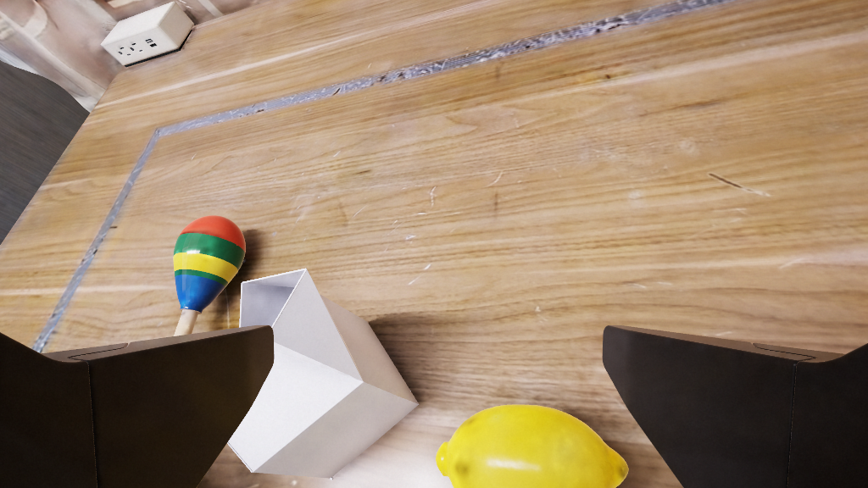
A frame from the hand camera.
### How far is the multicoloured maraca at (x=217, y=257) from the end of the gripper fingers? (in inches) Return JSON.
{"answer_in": 12.4}

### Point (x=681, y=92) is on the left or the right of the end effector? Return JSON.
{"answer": "right"}

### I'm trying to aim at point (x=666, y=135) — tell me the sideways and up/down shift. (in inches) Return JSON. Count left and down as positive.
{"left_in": -7.1, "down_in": -3.7}

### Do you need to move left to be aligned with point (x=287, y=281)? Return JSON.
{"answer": true}

